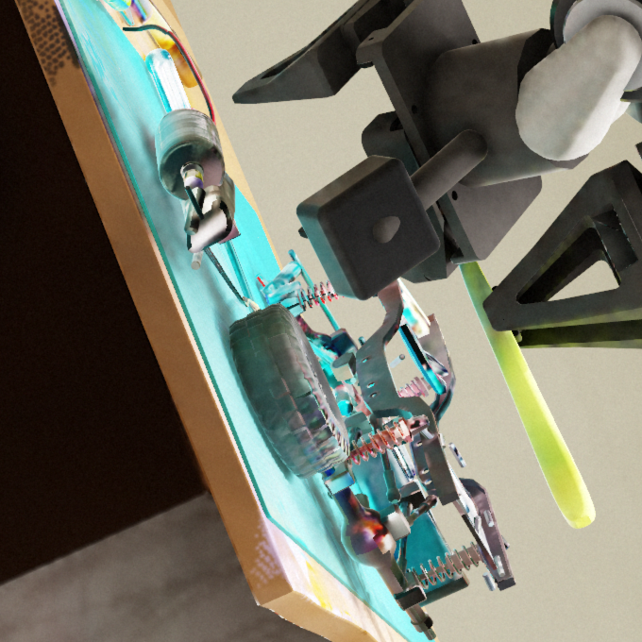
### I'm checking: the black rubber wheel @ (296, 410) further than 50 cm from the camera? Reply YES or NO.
YES.

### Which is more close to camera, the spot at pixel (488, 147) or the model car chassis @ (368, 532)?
It's the spot at pixel (488, 147).

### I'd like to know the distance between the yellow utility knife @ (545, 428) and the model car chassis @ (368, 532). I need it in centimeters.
It comes to 11.0 cm.

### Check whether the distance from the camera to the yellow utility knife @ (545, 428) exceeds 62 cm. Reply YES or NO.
YES.

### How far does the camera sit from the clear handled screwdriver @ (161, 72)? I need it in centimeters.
It's about 127.9 cm away.

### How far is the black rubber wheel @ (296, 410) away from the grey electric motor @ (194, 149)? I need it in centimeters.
That's roughly 12.7 cm.

